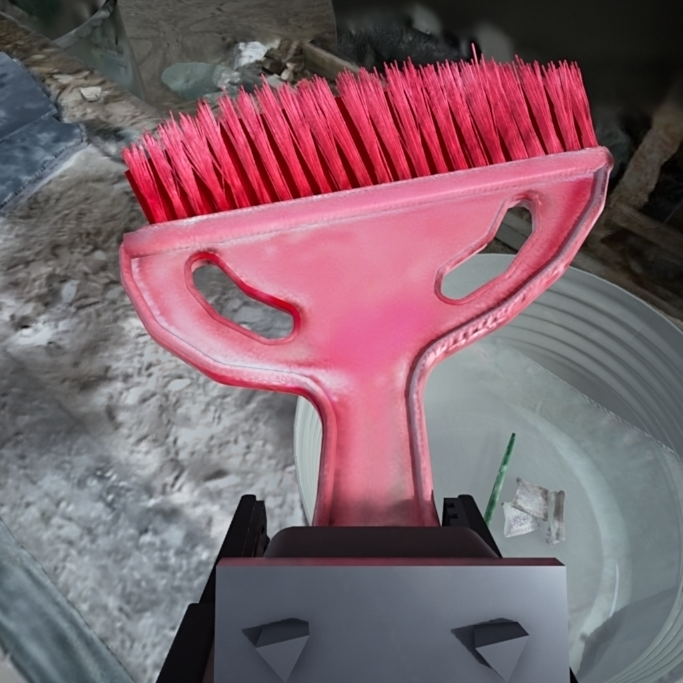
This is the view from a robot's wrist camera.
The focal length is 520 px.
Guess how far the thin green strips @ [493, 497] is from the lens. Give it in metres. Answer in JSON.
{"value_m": 0.309}

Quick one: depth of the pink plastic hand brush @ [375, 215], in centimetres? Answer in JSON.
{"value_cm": 17.8}

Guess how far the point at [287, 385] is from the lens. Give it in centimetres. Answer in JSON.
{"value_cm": 14.7}

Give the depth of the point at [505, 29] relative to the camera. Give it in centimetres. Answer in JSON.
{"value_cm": 118.5}

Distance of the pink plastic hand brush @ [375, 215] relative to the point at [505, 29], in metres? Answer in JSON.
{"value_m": 1.260}

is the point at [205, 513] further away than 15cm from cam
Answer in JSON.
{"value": true}

